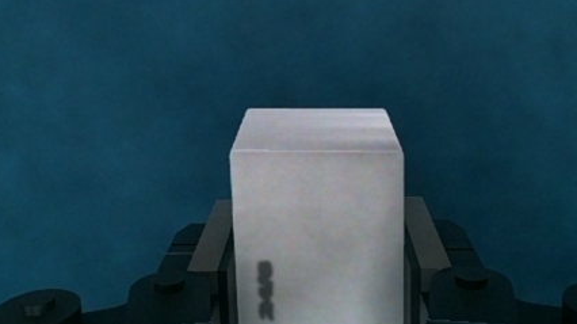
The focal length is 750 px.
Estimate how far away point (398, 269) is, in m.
0.129
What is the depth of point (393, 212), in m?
0.127
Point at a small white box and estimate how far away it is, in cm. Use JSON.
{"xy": [316, 282], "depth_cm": 13.0}
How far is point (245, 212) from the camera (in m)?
0.128
